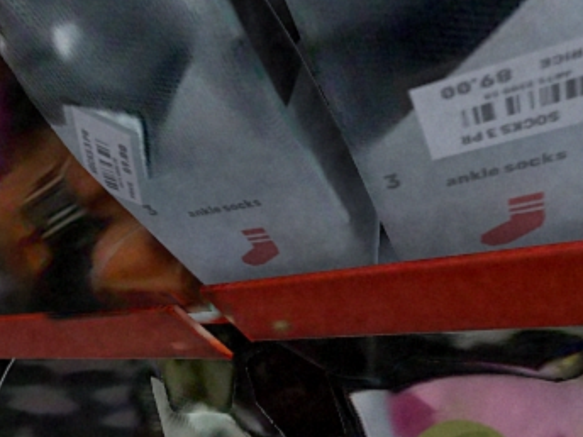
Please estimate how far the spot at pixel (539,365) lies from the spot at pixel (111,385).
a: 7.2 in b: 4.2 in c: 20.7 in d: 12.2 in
c
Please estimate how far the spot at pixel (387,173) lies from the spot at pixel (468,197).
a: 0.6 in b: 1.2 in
b
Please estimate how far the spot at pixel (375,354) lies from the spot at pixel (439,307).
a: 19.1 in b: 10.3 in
b
